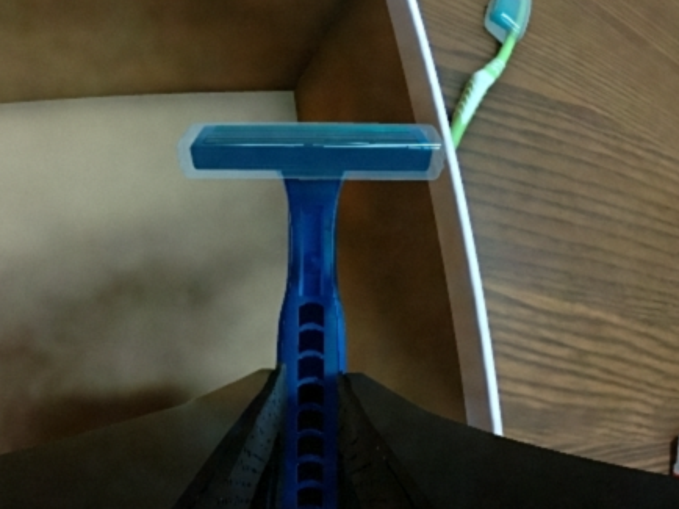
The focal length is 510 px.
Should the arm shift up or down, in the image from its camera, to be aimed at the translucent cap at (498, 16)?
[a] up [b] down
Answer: [a]
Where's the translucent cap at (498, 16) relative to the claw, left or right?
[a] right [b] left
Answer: [a]
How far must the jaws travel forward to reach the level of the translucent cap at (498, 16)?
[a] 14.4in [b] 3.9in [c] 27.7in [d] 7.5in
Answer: [d]
